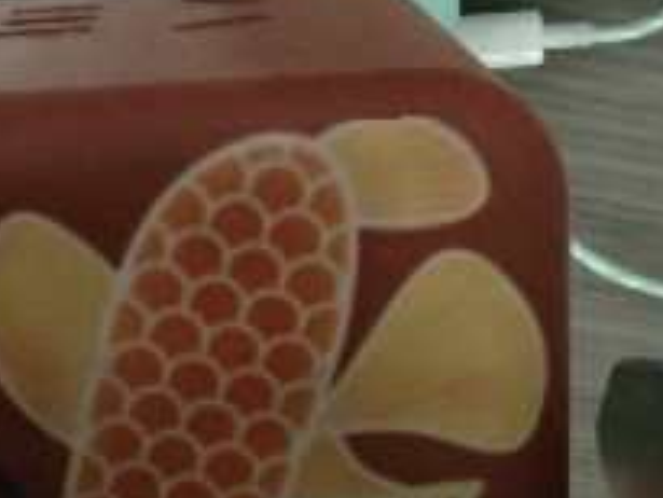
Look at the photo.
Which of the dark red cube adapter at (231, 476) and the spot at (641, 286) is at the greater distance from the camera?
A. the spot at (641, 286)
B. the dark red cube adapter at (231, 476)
A
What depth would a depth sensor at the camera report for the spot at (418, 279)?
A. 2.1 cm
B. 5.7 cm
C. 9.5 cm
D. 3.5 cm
C
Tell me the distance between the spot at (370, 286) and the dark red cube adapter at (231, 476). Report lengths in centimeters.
1.6 cm
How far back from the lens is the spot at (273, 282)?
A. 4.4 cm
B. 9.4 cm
B
